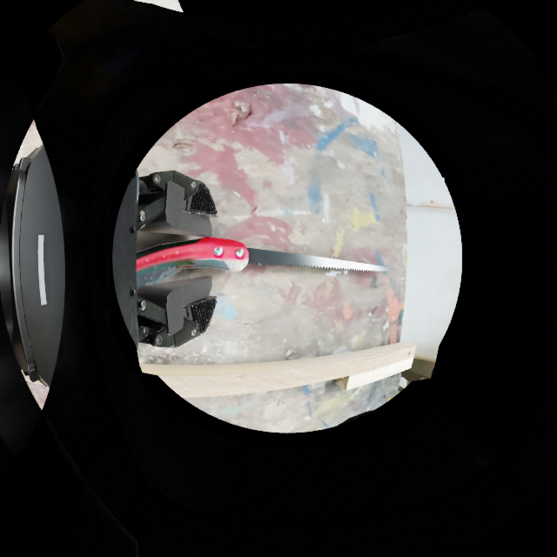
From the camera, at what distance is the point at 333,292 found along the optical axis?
0.963 ft

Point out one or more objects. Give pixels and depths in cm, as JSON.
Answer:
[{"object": "red handled pruning saw", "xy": [185, 253], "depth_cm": 18.5}, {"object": "long brown wooden strip", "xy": [275, 374], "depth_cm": 23.9}]

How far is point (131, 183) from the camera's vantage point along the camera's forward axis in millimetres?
70

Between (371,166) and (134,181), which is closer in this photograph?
(134,181)

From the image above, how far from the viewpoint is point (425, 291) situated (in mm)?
789

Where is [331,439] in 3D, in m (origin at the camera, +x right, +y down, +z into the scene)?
(0.004, 0.011, 0.014)

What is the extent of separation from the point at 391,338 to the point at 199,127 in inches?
16.43

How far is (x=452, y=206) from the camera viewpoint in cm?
67.9

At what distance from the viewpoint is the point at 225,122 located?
0.208m

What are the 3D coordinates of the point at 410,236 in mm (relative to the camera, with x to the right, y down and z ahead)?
(523, -167, 817)

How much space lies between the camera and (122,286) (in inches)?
2.81

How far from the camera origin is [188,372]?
203 mm

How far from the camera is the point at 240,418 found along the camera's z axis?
0.830 ft

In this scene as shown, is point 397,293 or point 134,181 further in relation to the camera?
point 397,293

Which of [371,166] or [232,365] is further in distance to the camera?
[371,166]

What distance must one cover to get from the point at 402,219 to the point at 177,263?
0.348 meters

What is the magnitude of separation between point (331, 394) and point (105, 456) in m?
0.356

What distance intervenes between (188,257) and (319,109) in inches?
10.24
